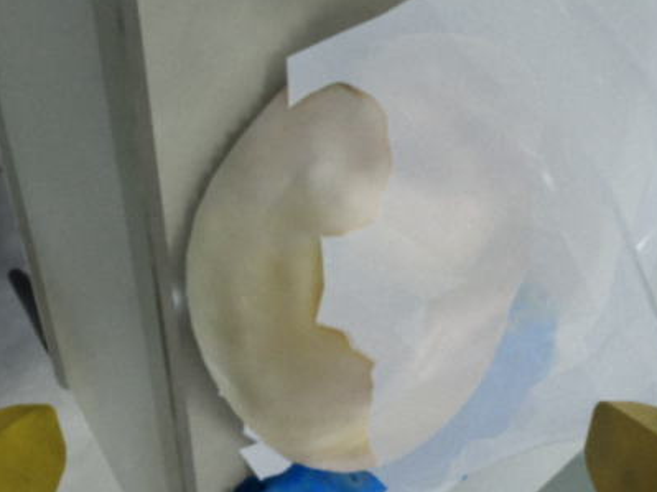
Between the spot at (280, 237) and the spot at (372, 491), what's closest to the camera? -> the spot at (280, 237)
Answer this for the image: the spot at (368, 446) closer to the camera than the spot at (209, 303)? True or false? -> false
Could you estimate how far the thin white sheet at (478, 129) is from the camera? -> about 11.1 cm
